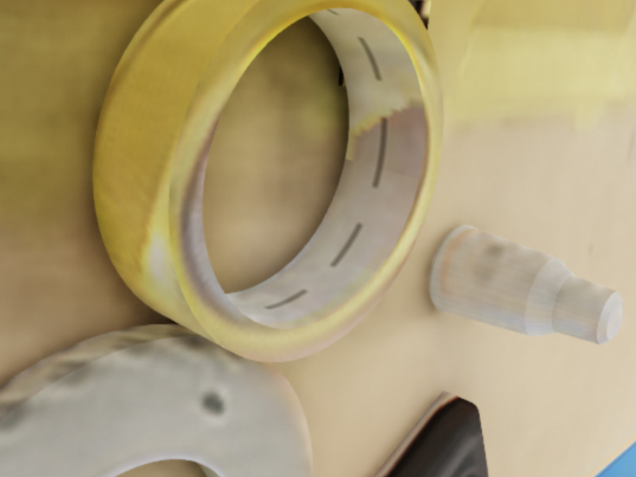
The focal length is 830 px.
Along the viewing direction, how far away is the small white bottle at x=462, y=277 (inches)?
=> It's roughly 11.0 inches from the lens.
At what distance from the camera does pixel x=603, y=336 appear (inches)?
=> Close to 10.2 inches.
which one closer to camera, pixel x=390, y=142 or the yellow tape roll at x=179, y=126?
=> The yellow tape roll at x=179, y=126 is closer to the camera.
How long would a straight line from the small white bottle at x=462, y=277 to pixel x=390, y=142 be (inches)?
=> It's about 3.0 inches.
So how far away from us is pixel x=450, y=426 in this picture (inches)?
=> Its depth is about 11.9 inches.
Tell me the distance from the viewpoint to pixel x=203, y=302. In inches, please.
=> It's roughly 6.7 inches from the lens.
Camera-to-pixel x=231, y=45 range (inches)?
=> That's 6.2 inches.
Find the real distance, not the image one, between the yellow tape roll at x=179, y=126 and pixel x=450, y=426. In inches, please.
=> It's about 7.5 inches.
